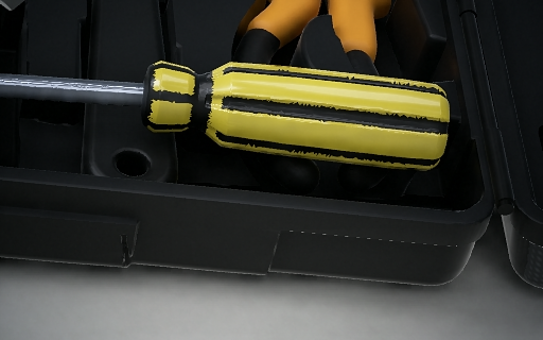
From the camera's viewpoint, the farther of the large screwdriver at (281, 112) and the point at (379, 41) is the point at (379, 41).
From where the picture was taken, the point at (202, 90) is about 47.1 cm away.
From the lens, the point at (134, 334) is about 45.8 cm away.
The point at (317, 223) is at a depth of 46.1 cm.
